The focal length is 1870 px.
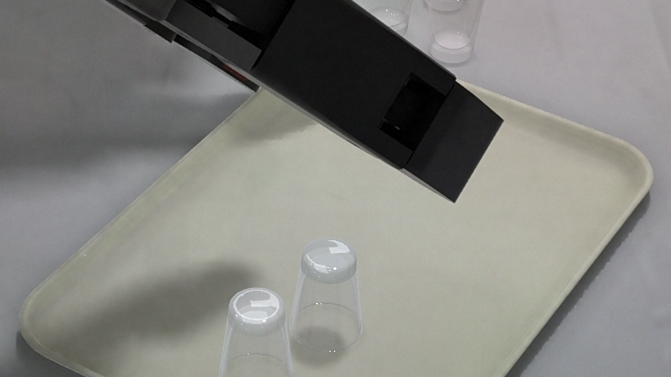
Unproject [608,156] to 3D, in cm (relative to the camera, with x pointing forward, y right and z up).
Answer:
(95.4, 13.9, 1.7)

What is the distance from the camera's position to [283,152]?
3.117ft

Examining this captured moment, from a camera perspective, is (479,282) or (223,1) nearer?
(223,1)

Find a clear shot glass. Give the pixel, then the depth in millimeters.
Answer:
[315,323], 827 millimeters

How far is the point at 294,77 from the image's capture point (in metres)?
0.637

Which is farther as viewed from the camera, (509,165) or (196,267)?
(509,165)

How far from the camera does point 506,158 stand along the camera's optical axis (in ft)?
3.127

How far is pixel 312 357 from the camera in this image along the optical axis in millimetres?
834

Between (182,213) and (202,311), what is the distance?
0.071 m

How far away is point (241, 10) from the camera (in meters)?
0.614

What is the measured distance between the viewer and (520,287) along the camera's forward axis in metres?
0.876

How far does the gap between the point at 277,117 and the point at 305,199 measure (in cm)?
6.9

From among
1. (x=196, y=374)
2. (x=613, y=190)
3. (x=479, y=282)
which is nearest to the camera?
(x=196, y=374)

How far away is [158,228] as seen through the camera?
90.0 centimetres

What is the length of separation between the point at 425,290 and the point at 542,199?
3.66 inches

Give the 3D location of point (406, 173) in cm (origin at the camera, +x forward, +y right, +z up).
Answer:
(71.6, 2.7, 0.6)

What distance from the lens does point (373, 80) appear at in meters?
0.661

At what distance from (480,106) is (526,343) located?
161 millimetres
